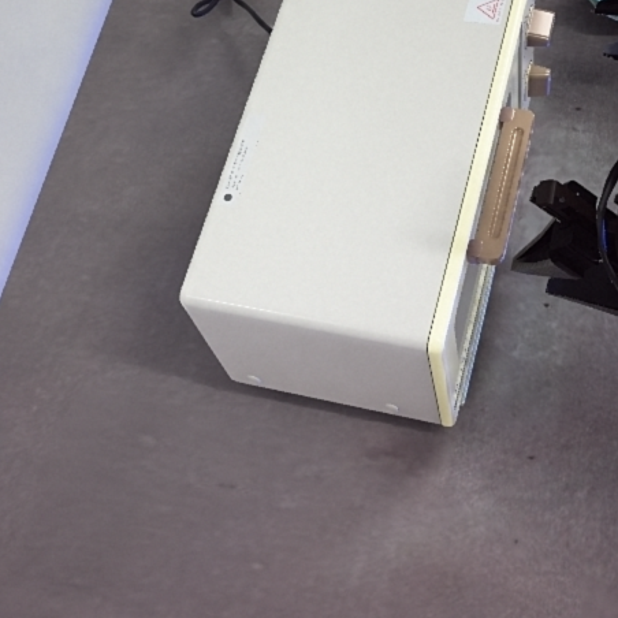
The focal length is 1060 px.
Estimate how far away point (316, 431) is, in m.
0.952
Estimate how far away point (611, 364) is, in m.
0.919
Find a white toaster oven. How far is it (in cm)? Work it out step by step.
Pixel: (431, 89)
Edge pixels: (236, 131), (515, 207)
Apparent size = sqrt((515 - 236)^2 + (207 - 131)^2) = 289 px
Real size: about 23.1 cm
Distance = focal length * real size / apparent size = 1060 * 23.1 / 289 = 84.7 cm
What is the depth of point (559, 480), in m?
0.885
